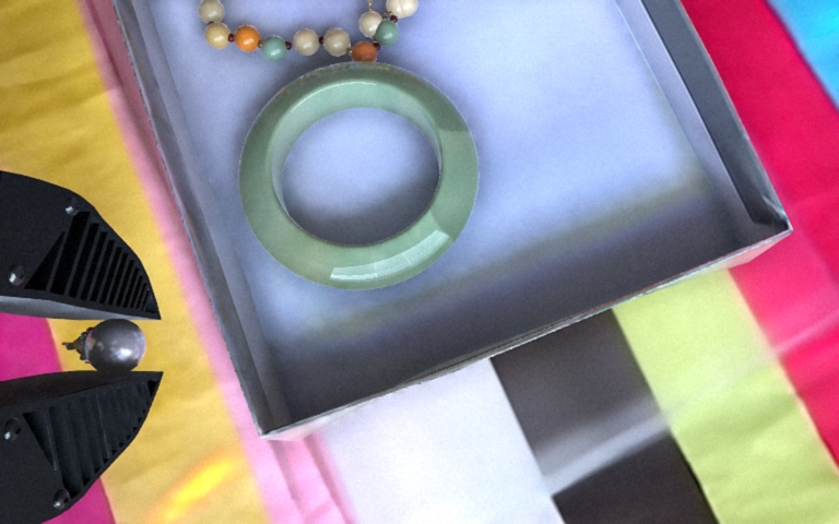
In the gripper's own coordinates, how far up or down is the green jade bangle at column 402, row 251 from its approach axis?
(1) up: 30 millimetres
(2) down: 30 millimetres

1

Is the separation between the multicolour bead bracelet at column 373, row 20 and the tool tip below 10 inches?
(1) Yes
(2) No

1

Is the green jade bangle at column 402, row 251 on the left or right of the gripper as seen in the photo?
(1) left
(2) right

2

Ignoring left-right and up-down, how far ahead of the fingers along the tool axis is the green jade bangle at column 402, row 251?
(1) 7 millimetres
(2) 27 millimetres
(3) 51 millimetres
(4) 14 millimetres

3

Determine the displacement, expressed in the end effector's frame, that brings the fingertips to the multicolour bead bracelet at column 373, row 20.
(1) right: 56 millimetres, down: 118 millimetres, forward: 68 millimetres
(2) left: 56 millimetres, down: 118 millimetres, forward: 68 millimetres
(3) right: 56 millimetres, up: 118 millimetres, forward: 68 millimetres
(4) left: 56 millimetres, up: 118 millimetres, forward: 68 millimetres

3

